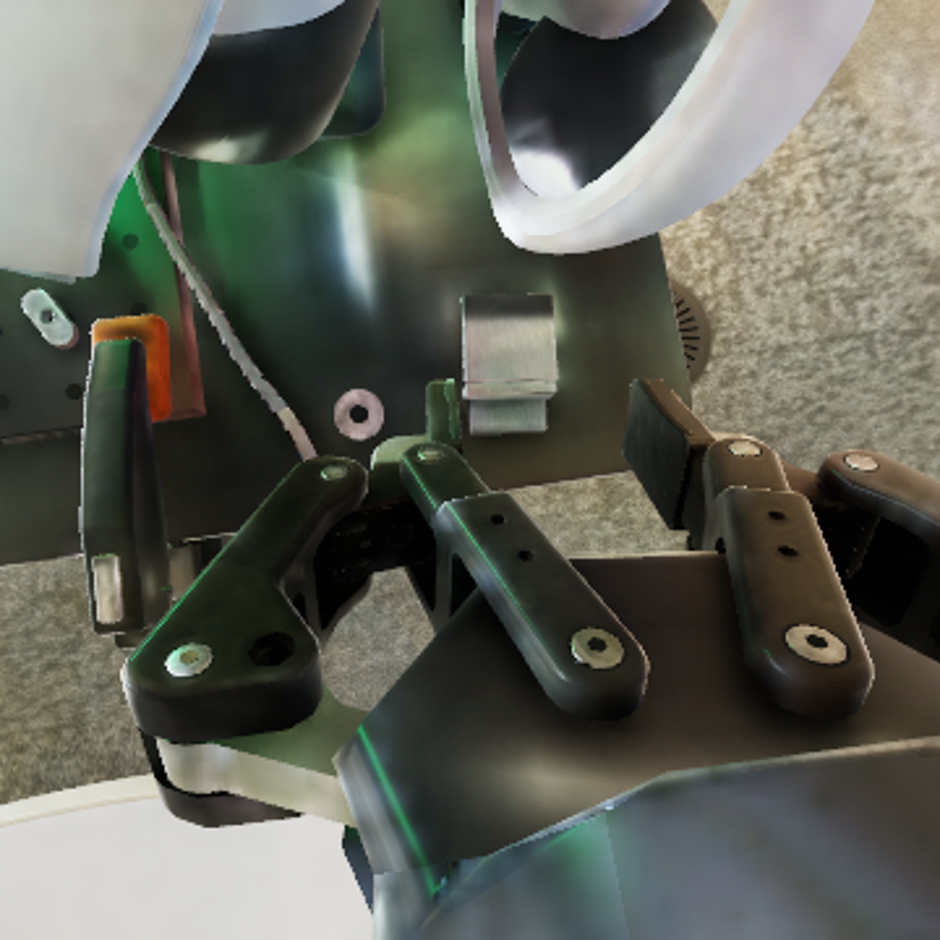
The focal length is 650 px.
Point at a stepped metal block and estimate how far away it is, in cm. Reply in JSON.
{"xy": [505, 369], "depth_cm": 22.4}
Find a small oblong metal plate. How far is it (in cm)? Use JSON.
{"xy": [63, 332], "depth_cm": 22.2}
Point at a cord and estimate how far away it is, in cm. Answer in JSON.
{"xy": [298, 437], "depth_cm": 21.3}
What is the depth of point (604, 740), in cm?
7.1
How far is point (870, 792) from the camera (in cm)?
3.8
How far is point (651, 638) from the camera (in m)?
0.084
